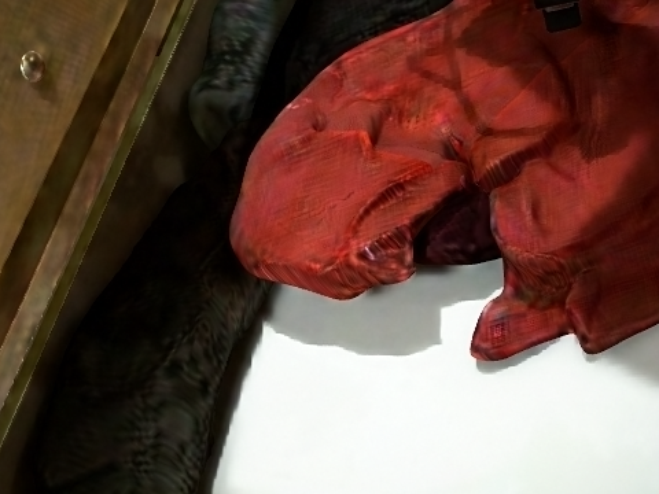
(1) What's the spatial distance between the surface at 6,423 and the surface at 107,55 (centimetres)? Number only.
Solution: 24.5
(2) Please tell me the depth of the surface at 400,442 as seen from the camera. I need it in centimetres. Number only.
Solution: 77.2
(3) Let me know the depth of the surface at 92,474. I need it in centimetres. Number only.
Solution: 74.3
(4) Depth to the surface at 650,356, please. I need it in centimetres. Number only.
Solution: 72.4
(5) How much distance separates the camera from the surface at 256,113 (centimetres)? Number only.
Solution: 86.4
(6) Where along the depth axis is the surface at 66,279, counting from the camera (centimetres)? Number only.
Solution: 78.5
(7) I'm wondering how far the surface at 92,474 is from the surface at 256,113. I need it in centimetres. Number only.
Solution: 28.2
